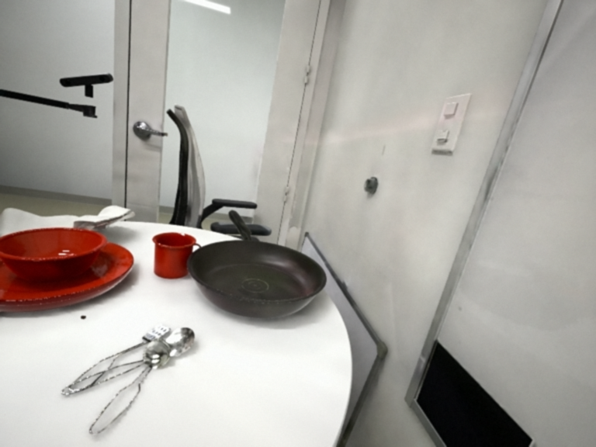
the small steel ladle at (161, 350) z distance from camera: 40.6 cm.
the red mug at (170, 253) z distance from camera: 60.0 cm.
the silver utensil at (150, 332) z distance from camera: 44.8 cm.
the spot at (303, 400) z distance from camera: 38.8 cm.
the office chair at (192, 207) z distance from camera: 116.7 cm.
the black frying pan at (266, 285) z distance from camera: 66.6 cm.
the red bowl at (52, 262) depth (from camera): 47.4 cm.
